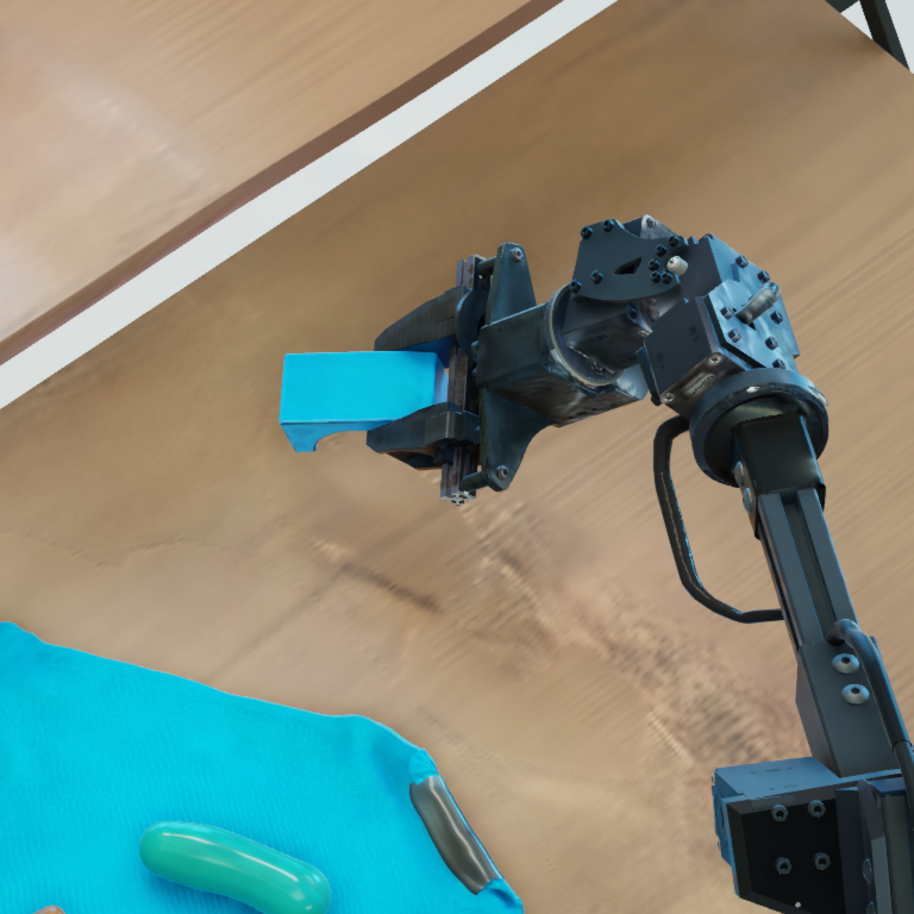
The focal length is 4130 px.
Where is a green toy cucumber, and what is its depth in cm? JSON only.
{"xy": [160, 847], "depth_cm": 154.1}
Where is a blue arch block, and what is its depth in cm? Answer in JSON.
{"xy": [407, 386], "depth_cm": 160.3}
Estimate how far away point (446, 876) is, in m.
1.560
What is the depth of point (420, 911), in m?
1.551
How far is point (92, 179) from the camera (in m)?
1.585
